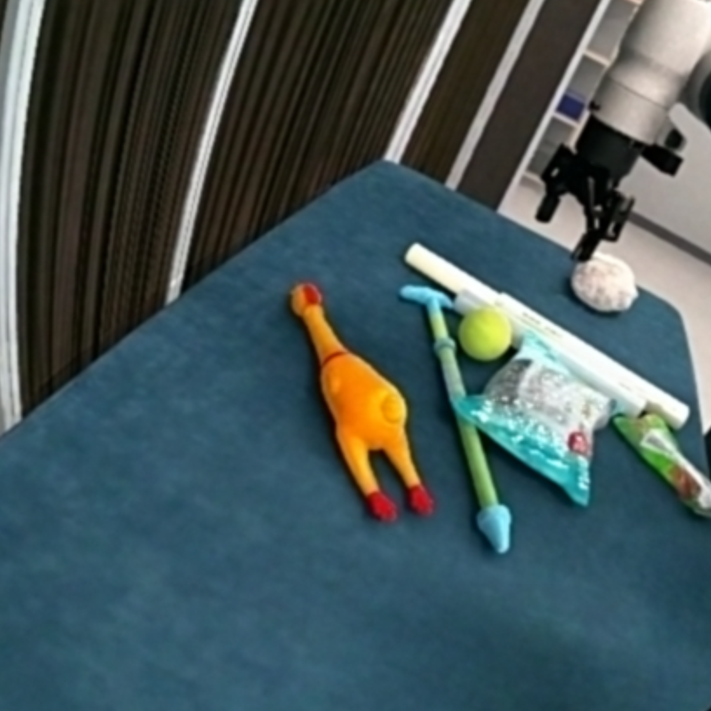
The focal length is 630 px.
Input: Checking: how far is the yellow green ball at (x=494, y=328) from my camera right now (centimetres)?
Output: 76.8 centimeters, roughly.
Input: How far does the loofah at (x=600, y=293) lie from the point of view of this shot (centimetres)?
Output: Somewhere near 100.3 centimeters.
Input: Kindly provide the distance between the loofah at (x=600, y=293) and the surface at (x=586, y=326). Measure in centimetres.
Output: Around 7.1 centimeters.
